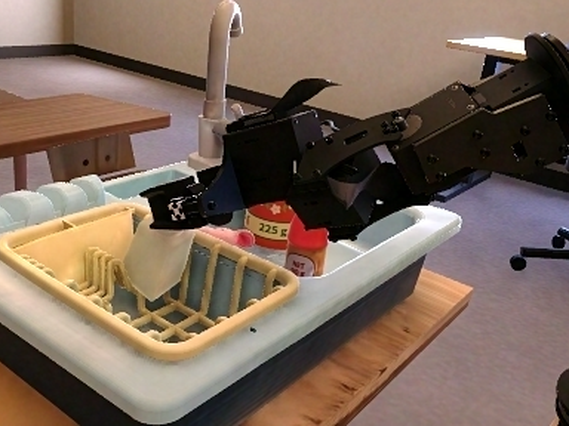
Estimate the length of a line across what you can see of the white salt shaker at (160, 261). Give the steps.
Actual span ≈ 4.4 cm
Edges: (127, 250), (183, 269)
Span in pixels = √((183 - 127)² + (269 - 250)²) = 59 px
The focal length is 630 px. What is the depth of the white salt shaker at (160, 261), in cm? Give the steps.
Distance from the camera = focal length × actual span / span in pixels = 630 × 4.4 / 59 = 47.0 cm
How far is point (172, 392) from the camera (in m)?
0.312
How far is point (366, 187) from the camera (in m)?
0.334
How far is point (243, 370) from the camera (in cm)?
34.9
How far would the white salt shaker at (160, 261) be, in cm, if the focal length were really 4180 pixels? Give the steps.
Distance from the camera = focal length × actual span / span in pixels = 4180 × 4.4 / 59 = 311.7 cm
